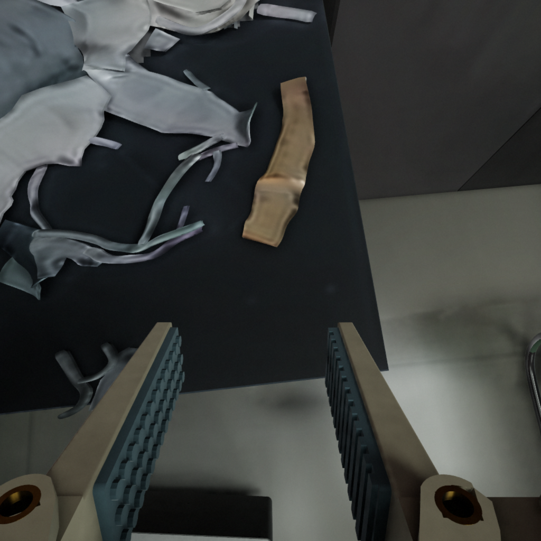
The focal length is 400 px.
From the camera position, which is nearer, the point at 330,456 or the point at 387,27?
the point at 387,27

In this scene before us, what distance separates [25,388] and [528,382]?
3.622ft

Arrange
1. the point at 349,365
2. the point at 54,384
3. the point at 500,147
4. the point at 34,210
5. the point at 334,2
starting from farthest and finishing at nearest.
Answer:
the point at 500,147, the point at 334,2, the point at 34,210, the point at 54,384, the point at 349,365

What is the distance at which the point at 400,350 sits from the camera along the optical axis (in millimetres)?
1025

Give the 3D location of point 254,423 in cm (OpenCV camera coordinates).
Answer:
(-3.8, 37.7, 97.8)

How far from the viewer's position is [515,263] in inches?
42.78

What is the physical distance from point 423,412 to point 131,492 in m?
1.045

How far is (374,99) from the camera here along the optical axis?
716 millimetres

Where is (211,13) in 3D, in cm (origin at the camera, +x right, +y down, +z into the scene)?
(-4.8, -20.8, 32.2)

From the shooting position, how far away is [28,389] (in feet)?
0.874

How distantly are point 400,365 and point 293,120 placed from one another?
2.781 feet

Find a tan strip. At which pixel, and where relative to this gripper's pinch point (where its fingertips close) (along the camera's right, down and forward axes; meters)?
(274, 190), offset (0.008, -0.085, 0.180)

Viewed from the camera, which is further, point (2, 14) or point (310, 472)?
point (310, 472)

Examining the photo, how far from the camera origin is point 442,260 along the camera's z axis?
108.9 centimetres

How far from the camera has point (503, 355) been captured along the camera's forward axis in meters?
1.022

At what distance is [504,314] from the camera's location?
1.050 meters

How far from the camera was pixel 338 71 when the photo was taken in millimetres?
640

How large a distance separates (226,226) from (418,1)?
46.3cm
